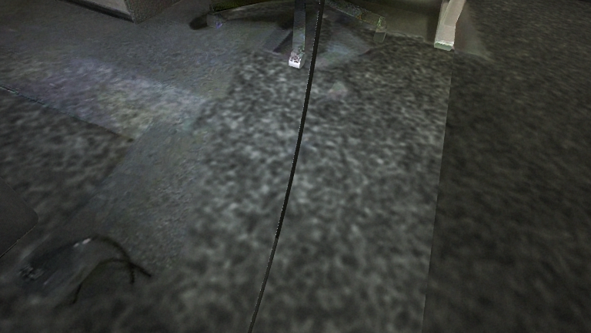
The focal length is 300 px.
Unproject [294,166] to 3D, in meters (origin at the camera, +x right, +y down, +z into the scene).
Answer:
(-0.001, 0.000, 0.320)

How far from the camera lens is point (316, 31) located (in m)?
0.266

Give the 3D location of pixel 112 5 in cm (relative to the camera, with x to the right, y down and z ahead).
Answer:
(-64.0, -56.1, 103.3)

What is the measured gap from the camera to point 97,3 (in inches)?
41.52

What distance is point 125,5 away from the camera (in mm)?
1009

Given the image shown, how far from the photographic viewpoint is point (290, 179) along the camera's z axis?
1.066ft

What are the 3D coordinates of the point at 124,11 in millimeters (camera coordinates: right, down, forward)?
(-597, -541, 1030)

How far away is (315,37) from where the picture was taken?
268mm

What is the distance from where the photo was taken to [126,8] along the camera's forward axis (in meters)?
1.018

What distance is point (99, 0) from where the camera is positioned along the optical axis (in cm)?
103.9

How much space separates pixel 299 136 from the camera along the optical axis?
1.013 feet

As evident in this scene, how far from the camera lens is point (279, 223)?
0.338 m
